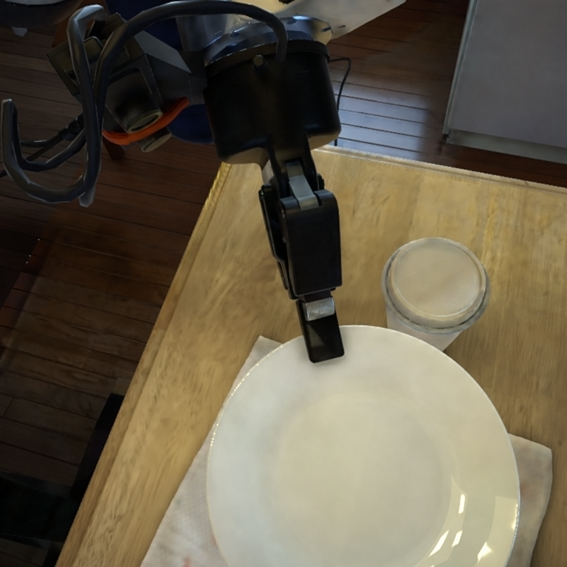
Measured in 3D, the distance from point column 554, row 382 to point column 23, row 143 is 20 inches.
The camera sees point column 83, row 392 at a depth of 61 inches.
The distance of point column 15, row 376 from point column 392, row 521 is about 58 inches.
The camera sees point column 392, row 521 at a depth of 13 inches.
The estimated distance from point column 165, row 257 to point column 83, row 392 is 17 inches.
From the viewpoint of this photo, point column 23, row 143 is 18 inches away.
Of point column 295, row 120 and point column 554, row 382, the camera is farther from point column 554, row 382.
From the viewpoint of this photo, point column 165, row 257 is 67 inches away.
